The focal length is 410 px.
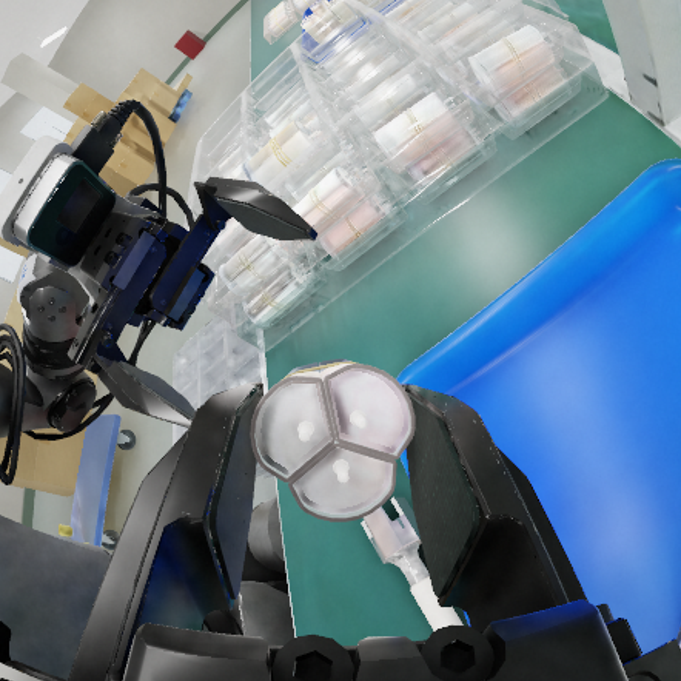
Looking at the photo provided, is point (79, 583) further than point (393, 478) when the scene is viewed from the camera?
Yes

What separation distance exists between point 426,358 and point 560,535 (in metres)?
0.13

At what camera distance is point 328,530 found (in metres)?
0.27

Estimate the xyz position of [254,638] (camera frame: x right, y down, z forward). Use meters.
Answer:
(-0.006, 0.021, 0.023)

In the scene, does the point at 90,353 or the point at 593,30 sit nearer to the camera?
the point at 90,353

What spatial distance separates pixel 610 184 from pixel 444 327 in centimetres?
15.9

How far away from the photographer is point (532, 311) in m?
0.22

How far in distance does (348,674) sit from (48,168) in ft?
0.61

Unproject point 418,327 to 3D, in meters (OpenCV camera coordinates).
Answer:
(0.056, -0.009, 0.289)

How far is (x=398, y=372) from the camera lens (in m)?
0.29

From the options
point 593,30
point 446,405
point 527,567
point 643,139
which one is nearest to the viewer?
point 527,567

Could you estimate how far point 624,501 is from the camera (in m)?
0.16

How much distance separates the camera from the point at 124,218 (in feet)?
0.55

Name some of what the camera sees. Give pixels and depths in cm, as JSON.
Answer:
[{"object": "filled clear tray", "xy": [418, 167], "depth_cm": 27.9}, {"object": "white metal post", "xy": [643, 48], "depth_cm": 15.4}]

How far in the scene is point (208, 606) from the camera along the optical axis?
2.31 inches

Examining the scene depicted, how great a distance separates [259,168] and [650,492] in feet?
1.14

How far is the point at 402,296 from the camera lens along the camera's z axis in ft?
1.01

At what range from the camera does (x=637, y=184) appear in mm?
179
